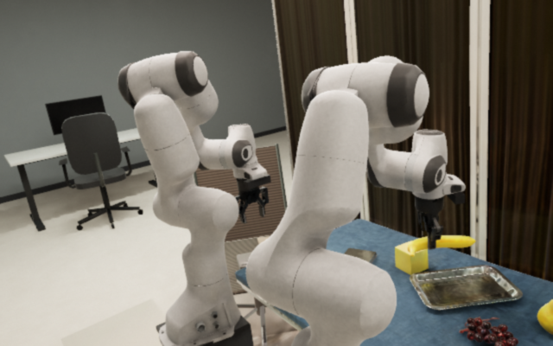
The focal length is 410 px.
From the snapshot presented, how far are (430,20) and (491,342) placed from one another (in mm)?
965

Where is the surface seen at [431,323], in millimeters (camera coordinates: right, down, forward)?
(389, 376, 1040)

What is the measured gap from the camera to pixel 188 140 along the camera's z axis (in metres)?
0.963

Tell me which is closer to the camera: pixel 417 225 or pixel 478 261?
pixel 478 261

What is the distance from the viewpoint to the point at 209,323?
1.070 metres

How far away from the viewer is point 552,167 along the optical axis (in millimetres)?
1208

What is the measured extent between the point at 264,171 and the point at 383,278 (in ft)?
2.743

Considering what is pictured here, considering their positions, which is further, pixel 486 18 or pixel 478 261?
pixel 478 261

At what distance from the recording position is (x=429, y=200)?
1.100 meters

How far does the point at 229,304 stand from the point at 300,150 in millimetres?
620

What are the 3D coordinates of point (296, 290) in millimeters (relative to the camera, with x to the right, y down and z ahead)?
(29, 170, 602)

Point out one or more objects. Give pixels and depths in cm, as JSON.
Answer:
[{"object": "silver metal tray", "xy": [455, 281], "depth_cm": 119.8}, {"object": "yellow banana", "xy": [449, 242], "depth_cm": 117.0}]

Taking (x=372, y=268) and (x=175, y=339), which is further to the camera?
(x=175, y=339)

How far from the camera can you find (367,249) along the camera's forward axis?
4.763 ft

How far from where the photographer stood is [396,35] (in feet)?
4.775

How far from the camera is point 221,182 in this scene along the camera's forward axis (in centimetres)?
229.2

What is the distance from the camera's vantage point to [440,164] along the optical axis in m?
0.990

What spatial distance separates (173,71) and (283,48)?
1224 millimetres
